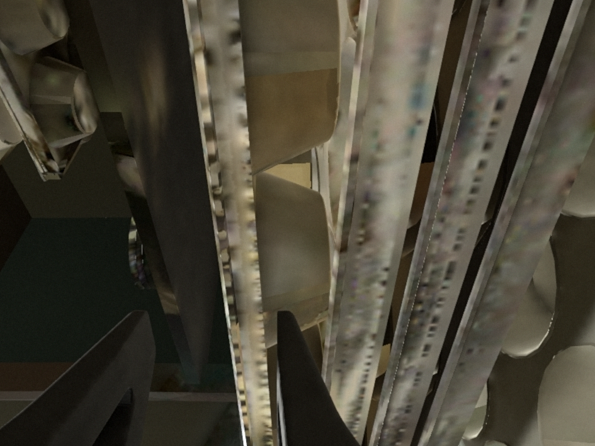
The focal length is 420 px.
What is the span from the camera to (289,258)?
15.2 centimetres

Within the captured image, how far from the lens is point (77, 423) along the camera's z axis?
0.201 feet

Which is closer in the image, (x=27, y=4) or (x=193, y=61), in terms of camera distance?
(x=193, y=61)

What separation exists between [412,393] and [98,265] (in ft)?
3.200

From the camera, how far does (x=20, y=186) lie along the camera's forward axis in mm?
1000

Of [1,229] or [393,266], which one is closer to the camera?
[393,266]

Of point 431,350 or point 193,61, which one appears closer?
point 193,61

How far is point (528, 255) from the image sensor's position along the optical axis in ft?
0.382

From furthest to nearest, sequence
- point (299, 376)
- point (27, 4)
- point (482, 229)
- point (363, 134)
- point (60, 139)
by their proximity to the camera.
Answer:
point (60, 139) > point (27, 4) > point (482, 229) > point (363, 134) > point (299, 376)

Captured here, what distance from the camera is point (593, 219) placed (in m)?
0.141

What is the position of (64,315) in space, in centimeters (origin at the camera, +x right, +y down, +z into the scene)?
(-49.5, 19.4, 89.3)

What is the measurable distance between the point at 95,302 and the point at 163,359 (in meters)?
0.216

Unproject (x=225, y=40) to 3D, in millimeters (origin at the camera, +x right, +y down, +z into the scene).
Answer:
(-15, -38, 86)

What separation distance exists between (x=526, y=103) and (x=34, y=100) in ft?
1.051

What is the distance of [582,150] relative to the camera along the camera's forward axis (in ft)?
0.323

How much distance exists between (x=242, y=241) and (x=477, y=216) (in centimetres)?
6.0

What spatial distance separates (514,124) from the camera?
4.49 inches

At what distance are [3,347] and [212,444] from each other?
0.468 meters

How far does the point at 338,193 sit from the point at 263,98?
8.5 centimetres

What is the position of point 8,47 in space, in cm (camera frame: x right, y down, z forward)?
(-19.5, -11.9, 26.9)

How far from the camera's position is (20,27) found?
25.9 cm

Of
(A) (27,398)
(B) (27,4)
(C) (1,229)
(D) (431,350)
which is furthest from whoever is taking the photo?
(C) (1,229)

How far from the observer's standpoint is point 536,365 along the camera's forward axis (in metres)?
0.175
